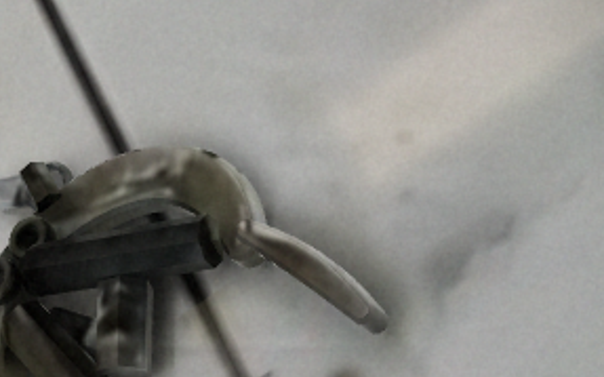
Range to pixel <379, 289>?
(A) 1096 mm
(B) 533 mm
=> (B)
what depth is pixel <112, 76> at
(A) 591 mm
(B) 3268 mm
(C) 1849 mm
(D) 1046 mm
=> (A)
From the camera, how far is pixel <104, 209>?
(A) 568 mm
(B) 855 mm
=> (A)
